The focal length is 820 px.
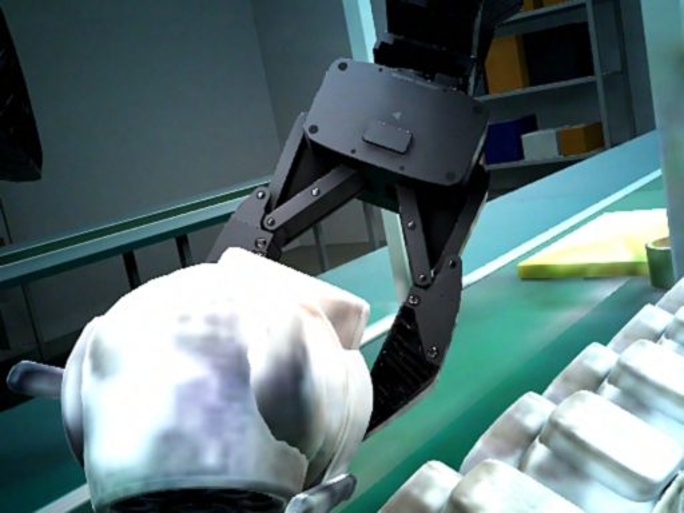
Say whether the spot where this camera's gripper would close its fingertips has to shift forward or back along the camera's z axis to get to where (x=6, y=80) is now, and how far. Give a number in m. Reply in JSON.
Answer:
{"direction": "back", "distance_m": 0.040}

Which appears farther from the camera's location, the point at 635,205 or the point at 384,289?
the point at 635,205

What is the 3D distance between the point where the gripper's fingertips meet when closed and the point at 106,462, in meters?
0.03

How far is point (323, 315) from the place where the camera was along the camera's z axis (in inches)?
10.58

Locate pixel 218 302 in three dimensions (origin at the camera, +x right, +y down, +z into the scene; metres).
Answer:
(-0.034, 0.013, 0.228)

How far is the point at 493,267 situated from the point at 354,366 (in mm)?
1206

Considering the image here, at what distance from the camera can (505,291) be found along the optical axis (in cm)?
130.4

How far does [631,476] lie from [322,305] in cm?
27.9

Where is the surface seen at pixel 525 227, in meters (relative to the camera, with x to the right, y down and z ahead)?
(0.403, -0.063, 1.800)

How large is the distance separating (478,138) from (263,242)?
0.356 ft

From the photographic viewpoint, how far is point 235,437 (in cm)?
21.3

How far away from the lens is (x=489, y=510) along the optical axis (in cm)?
42.0

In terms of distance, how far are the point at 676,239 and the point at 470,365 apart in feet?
0.92

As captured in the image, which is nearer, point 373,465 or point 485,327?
point 373,465

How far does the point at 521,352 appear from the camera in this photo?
1008 millimetres

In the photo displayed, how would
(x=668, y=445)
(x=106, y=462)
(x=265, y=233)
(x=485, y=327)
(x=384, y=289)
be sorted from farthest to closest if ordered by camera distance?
(x=384, y=289), (x=485, y=327), (x=668, y=445), (x=265, y=233), (x=106, y=462)

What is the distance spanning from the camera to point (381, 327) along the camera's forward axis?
122.8cm

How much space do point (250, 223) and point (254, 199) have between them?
0.040 ft

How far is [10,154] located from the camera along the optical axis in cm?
16.5

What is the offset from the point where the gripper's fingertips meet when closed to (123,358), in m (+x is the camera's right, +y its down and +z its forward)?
(0.012, -0.005, 0.022)

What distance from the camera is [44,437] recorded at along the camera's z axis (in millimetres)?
1030

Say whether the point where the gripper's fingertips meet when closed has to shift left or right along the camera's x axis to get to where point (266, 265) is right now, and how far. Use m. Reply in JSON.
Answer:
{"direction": "right", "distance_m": 0.045}

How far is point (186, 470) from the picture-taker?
0.21 meters

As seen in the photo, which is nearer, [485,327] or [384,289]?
[485,327]

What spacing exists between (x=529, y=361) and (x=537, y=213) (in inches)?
40.99

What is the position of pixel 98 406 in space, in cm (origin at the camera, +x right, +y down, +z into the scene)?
(-6.5, 4.0, 22.0)

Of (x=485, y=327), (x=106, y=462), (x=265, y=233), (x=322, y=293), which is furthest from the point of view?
(x=485, y=327)
